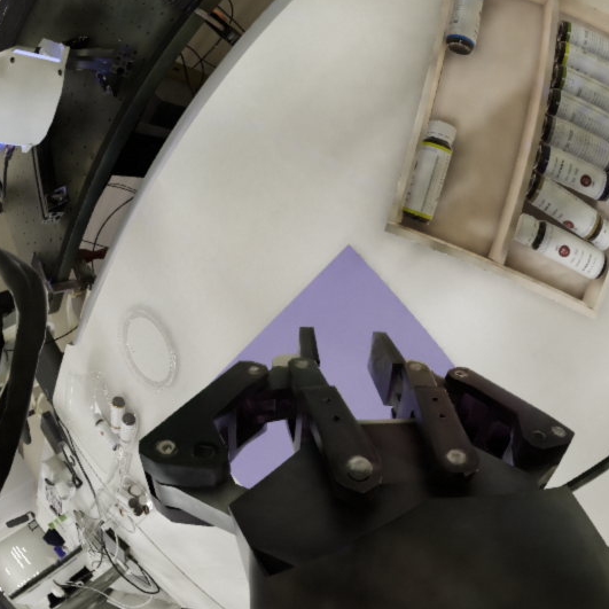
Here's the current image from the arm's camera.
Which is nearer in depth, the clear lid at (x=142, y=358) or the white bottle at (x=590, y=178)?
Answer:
the white bottle
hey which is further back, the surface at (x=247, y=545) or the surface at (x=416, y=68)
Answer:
the surface at (x=416, y=68)
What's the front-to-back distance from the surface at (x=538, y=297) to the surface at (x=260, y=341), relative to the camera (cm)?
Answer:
11.5 cm
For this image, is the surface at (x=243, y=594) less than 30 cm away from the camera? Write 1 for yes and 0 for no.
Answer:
0
